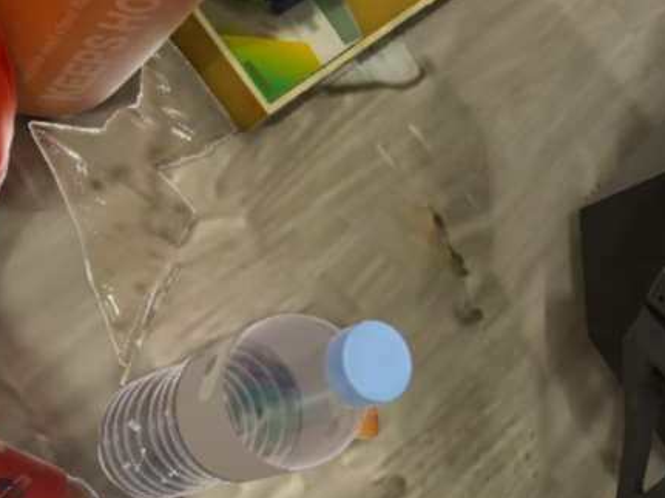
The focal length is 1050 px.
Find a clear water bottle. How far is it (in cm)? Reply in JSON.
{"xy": [233, 383], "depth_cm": 39.8}
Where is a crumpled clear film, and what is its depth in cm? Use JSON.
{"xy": [142, 232], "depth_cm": 55.3}
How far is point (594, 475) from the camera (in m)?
0.69
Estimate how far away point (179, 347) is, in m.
0.56
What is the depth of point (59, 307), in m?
0.54
